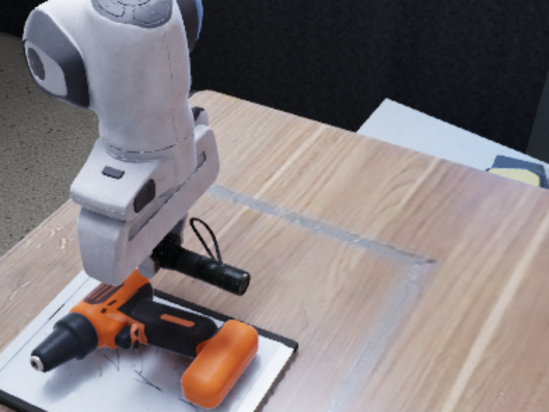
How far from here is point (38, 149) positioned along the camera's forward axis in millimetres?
2780

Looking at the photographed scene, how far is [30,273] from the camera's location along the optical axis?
1064 millimetres

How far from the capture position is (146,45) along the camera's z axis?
72.6cm

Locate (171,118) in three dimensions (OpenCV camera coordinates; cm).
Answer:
(-9.0, -7.7, 78.1)

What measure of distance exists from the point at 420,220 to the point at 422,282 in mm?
115

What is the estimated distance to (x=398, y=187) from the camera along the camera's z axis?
1205 millimetres

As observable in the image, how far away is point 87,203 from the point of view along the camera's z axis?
0.78 m

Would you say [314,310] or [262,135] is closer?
[314,310]

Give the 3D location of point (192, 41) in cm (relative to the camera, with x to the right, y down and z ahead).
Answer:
(-8.0, -16.1, 87.2)

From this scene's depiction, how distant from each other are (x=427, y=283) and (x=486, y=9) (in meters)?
1.50

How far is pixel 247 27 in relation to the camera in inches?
109.67

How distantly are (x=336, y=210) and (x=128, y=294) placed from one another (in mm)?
332

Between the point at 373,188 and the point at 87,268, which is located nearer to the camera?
the point at 87,268

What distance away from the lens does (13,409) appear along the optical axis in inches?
35.30

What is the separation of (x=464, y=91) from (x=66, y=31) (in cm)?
191.6

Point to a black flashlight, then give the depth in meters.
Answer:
[168, 259], 0.899 meters

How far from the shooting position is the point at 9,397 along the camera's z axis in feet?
2.95

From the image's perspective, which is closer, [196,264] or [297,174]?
[196,264]
